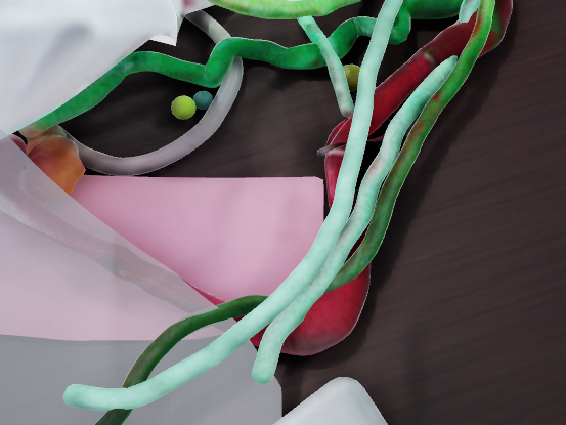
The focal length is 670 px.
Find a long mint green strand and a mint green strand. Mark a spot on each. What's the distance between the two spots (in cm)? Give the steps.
Long mint green strand: at (160, 384), depth ~ 20.7 cm
Mint green strand: at (298, 311), depth ~ 21.7 cm
Difference across the image ~ 4.6 cm
Depth difference = 21.7 - 20.7 = 1.0 cm
Straight-line distance = sqrt(difference across the image**2 + depth difference**2) = sqrt(4.6**2 + 1.0**2) = 4.7 cm
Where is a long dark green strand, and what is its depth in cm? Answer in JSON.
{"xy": [410, 152], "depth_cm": 24.1}
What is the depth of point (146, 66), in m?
0.268
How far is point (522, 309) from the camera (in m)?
0.235
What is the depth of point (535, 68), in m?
0.278
